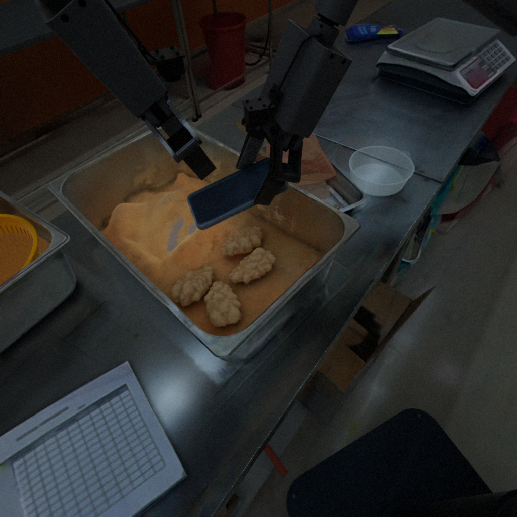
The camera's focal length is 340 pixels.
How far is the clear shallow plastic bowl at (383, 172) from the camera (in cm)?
79.2
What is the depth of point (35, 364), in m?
0.593
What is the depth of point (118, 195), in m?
0.777
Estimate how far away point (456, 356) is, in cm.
143.6
